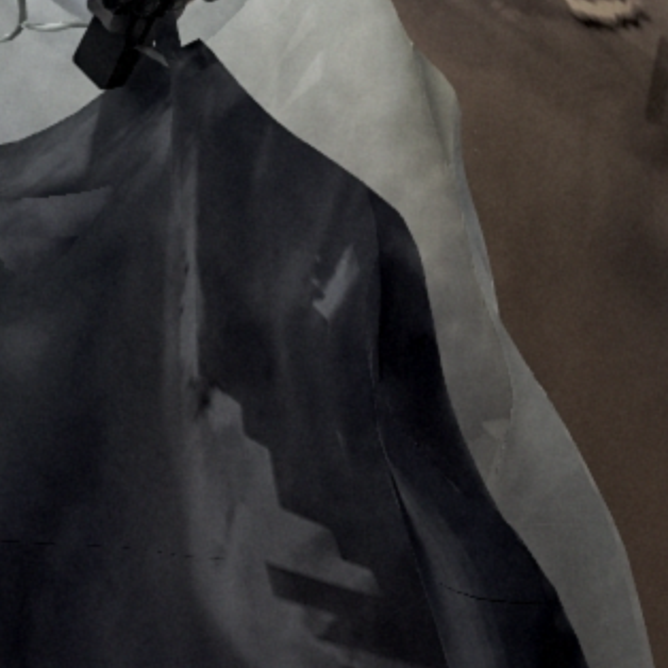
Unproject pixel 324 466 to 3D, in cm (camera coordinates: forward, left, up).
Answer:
(218.8, 0.4, -5.3)

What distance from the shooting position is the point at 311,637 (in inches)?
87.35

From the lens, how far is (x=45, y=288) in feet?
7.514

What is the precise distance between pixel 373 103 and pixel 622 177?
0.124 m

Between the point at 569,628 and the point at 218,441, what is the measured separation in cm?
19.8

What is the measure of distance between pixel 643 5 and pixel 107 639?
1.177 ft

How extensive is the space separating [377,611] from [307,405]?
9.0cm

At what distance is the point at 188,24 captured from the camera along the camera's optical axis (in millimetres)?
2374

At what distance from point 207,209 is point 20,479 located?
16.7 cm

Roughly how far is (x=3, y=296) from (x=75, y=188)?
0.204ft

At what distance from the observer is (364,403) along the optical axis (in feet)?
7.050

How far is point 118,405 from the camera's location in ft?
7.423

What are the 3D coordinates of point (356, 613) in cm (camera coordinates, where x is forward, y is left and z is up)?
(220.9, -0.9, -11.2)

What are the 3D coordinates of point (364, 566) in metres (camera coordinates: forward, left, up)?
(2.199, -0.012, -0.093)

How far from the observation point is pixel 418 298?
2.141 meters

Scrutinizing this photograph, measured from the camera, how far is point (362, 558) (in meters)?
2.197

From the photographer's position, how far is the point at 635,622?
227.3 centimetres

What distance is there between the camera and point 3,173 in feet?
7.588
